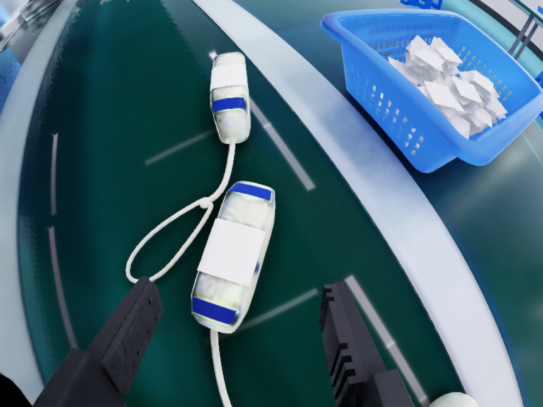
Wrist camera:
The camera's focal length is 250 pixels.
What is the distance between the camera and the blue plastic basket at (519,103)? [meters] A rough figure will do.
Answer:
0.17
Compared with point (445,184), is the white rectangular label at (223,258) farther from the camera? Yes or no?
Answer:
no
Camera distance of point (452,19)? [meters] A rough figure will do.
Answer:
0.19
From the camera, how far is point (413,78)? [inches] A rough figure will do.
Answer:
8
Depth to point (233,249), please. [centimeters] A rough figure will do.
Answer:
12
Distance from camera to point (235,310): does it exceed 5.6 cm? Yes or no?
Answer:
yes
